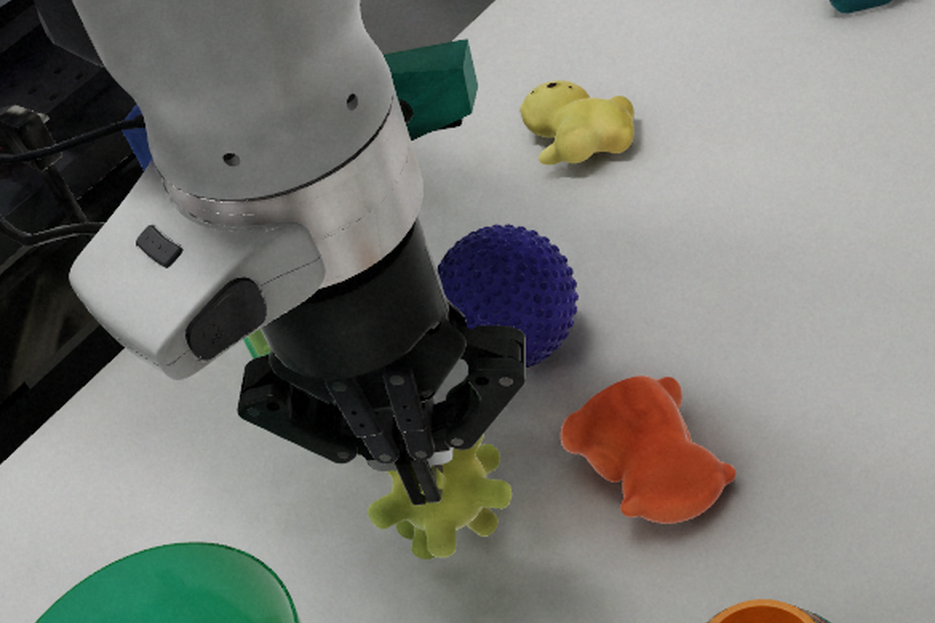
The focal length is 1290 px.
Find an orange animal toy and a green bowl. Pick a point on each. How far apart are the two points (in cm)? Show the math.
Orange animal toy: at (625, 438), depth ≈ 66.1 cm
Green bowl: at (184, 620), depth ≈ 65.7 cm
Gap across the image ≈ 24.3 cm
Depth gap = 66.1 − 65.7 = 0.4 cm
Straight-line distance = √(gap across the image² + depth gap²) = √(24.3² + 0.4²) = 24.3 cm
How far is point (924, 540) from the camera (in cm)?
62.0
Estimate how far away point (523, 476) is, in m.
0.713
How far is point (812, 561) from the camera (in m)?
0.628
